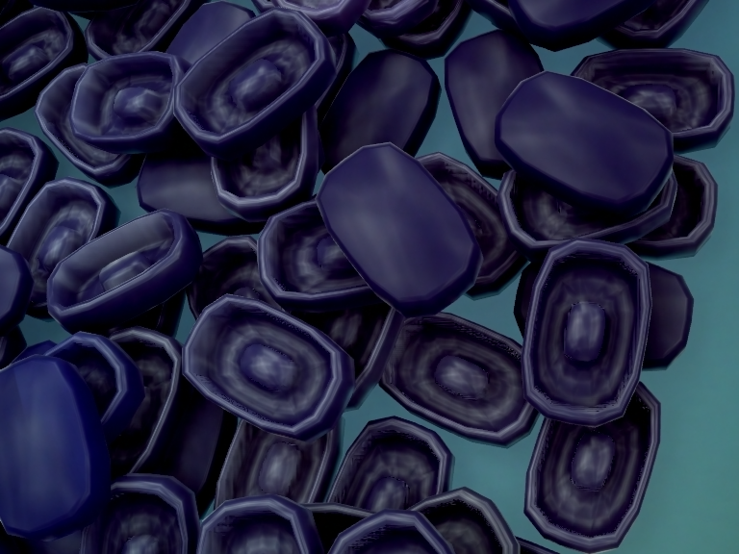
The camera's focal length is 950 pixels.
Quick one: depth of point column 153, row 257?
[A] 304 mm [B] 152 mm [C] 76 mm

[A]

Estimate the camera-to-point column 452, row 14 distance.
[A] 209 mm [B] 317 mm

[B]

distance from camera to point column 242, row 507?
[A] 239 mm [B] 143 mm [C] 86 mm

[A]

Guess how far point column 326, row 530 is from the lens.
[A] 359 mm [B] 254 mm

[B]

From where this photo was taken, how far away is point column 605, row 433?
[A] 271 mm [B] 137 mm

[A]

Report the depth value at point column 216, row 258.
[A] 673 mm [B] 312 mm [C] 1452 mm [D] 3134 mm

[B]

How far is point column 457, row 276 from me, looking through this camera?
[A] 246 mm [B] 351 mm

[A]

